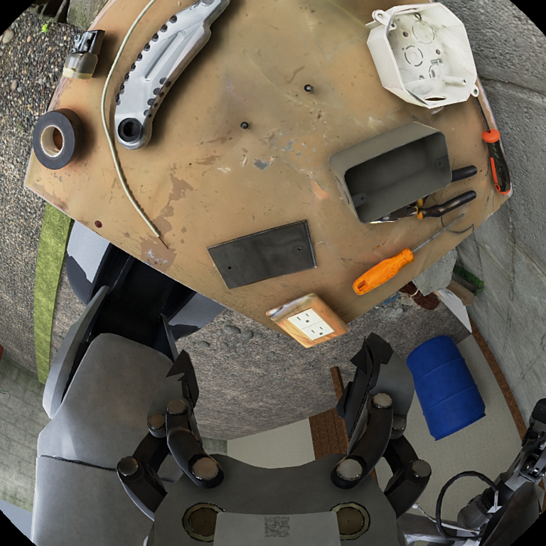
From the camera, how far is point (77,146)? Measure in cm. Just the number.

15.4

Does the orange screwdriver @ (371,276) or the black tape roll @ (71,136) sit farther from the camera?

orange screwdriver

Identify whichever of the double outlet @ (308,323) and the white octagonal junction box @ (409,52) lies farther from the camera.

double outlet

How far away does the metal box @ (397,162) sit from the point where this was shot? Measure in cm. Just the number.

20.7

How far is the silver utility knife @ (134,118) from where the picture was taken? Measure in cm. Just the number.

14.9

